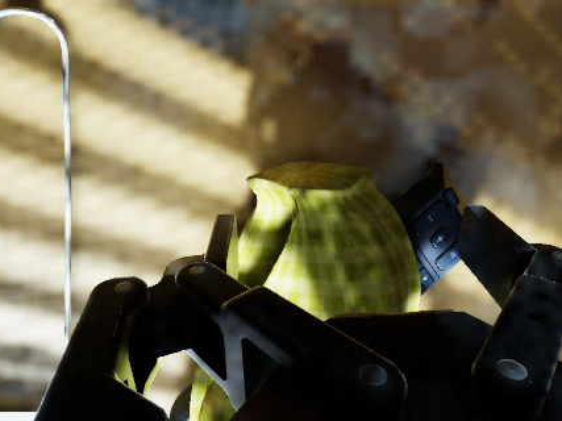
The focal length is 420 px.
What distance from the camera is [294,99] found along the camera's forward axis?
0.17 m

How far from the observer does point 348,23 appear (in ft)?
0.55

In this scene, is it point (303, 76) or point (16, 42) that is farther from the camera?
point (303, 76)

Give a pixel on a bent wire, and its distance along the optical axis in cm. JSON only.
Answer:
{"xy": [65, 65], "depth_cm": 14.4}

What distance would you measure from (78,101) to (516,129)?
0.20 meters

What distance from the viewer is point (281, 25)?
0.532 ft

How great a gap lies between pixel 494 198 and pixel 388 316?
0.520ft

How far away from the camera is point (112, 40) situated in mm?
148

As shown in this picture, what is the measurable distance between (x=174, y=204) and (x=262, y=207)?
39mm

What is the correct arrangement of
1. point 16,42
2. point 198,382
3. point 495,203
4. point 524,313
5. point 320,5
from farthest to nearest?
point 495,203, point 198,382, point 320,5, point 16,42, point 524,313

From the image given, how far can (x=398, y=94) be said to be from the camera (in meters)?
0.19

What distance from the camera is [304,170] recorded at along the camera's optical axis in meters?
0.17

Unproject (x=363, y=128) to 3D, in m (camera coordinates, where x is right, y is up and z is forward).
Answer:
(0.037, 0.037, 0.189)

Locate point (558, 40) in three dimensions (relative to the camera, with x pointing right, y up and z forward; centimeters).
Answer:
(13.2, 8.1, 20.0)

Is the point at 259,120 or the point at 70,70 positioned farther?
the point at 259,120

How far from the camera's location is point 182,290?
0.363ft

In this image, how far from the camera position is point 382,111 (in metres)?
0.19

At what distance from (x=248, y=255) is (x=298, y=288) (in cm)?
2.6
